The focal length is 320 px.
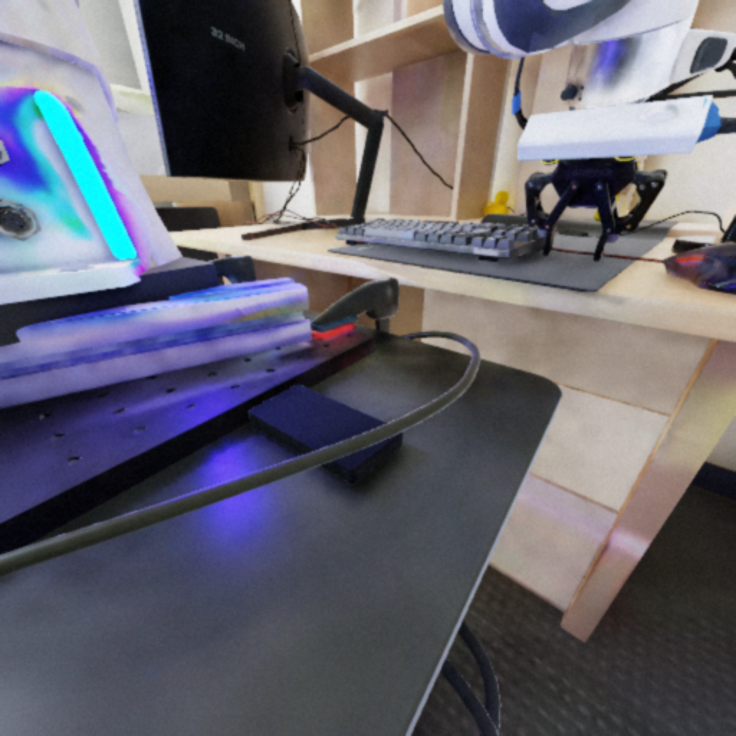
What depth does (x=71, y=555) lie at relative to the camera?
0.115m

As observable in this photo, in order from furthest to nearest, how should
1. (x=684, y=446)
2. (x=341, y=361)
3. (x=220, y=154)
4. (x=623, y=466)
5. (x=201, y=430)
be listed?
1. (x=220, y=154)
2. (x=623, y=466)
3. (x=684, y=446)
4. (x=341, y=361)
5. (x=201, y=430)

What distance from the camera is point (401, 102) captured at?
1132mm

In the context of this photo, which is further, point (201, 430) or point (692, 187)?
point (692, 187)

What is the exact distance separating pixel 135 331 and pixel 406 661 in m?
0.195

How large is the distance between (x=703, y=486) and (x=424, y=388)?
136.9cm

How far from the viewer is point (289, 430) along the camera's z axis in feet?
0.529

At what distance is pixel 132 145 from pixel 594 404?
71.62 inches

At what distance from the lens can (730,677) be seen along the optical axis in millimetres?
630

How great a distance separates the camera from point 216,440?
169mm

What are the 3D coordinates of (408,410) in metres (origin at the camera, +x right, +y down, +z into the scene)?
(0.025, 0.026, 0.193)

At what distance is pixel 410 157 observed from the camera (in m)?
1.182

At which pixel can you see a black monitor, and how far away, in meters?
(196, 72), 0.564 meters

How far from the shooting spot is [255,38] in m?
0.634

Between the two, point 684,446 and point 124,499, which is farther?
point 684,446

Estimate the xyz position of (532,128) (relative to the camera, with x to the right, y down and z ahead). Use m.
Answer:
(0.158, -0.230, 0.307)

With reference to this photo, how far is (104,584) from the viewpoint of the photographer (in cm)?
10.6

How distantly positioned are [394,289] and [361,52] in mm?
1118
